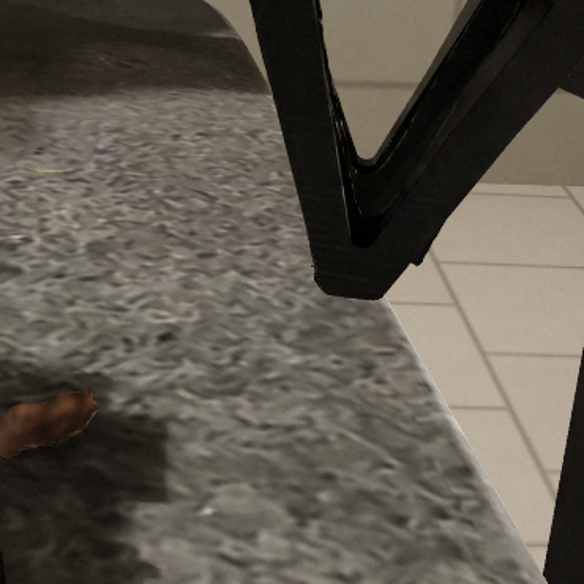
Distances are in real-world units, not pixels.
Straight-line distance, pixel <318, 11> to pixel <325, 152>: 23 mm.
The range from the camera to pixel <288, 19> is 245 mm.
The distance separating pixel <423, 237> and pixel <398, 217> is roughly 6 mm.
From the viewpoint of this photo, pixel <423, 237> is 268 mm away.
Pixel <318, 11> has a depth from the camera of 258 mm.
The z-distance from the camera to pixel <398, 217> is 266 mm.
